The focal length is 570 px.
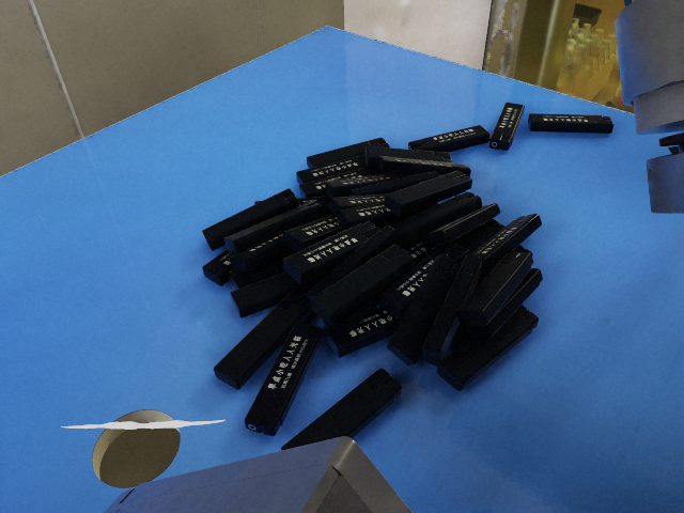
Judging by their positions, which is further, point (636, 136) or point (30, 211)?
point (636, 136)

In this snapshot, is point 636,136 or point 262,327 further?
point 636,136

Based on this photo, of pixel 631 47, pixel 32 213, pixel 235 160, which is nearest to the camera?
pixel 631 47

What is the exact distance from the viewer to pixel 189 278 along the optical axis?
1.418ft

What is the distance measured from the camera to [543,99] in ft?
2.04

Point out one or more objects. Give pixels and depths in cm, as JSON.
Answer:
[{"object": "black lighter", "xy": [359, 398], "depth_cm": 33.5}]

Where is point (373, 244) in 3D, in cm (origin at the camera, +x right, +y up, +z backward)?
(2.2, 0.9, -40.3)

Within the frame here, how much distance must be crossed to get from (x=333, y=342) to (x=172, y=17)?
0.78m

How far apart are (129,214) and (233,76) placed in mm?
271

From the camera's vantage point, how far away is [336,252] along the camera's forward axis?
0.40 metres

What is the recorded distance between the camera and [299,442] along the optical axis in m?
0.31

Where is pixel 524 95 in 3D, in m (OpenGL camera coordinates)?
(0.200, 0.177, -0.632)

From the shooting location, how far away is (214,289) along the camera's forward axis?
16.65 inches

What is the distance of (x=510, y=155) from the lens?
0.54m

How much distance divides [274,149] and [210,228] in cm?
14.4

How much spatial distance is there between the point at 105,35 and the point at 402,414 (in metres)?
0.79

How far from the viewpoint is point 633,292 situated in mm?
408

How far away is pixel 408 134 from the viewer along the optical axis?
22.77 inches
